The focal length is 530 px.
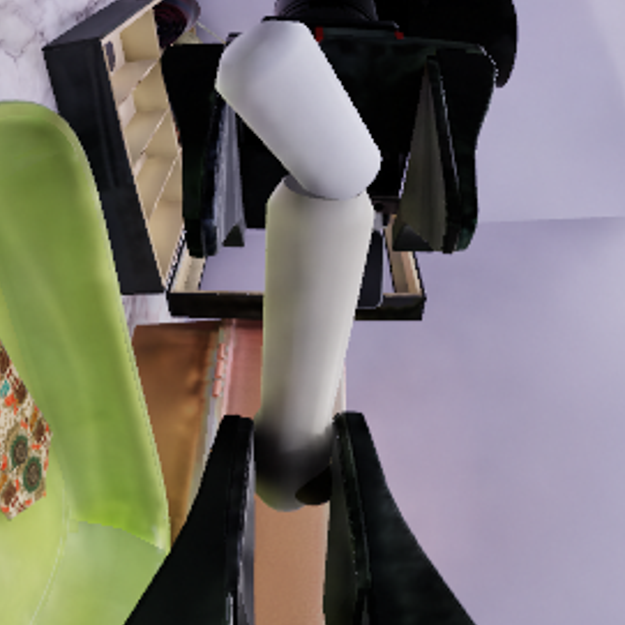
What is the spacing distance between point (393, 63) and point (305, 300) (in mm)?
116

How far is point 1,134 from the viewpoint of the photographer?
0.670 feet

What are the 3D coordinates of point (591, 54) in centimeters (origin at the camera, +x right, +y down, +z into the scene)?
(44.1, -38.2, 67.6)

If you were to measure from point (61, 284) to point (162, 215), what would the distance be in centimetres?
30.5

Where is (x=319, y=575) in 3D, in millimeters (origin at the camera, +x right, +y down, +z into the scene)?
(8, 204, 379)

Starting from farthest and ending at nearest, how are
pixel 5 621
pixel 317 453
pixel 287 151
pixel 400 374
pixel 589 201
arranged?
pixel 589 201 > pixel 400 374 > pixel 5 621 > pixel 317 453 > pixel 287 151

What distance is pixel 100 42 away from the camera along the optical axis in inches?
12.95

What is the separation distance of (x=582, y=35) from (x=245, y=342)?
2.161 ft

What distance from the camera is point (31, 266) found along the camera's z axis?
0.286 metres

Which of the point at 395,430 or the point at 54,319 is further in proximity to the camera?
the point at 395,430

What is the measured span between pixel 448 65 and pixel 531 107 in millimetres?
710

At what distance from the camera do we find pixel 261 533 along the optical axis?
0.400 meters

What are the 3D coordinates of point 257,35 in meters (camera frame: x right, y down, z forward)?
(-0.007, -0.039, 0.067)

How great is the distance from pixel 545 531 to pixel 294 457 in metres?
0.594

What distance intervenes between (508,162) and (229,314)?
574 mm

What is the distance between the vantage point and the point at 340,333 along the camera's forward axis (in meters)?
0.099

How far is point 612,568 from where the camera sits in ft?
1.750

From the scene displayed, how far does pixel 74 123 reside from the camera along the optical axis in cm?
37.3

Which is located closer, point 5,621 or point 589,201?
point 5,621

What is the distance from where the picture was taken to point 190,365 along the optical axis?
50.6cm

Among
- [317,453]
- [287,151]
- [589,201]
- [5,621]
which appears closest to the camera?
[287,151]

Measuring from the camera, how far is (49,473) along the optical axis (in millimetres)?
346

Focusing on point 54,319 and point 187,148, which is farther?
point 54,319
